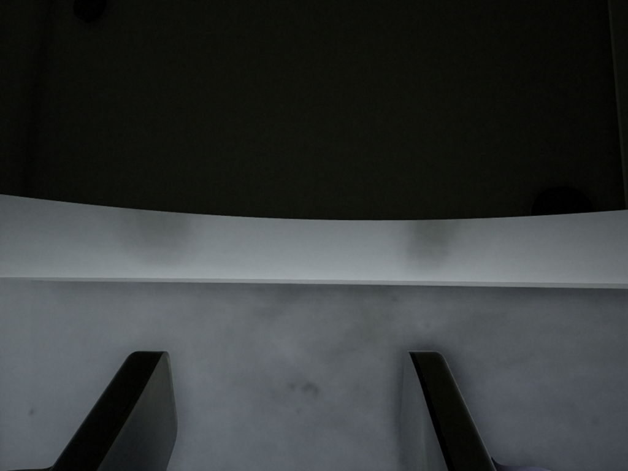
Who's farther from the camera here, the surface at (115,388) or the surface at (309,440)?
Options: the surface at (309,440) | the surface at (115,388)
the surface at (309,440)
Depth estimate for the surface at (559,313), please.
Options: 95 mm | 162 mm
95 mm
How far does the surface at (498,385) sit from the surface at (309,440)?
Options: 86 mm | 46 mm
46 mm
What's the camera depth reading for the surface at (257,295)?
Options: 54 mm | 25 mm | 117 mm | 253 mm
117 mm
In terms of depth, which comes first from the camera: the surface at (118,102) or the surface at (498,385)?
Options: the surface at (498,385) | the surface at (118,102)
the surface at (498,385)
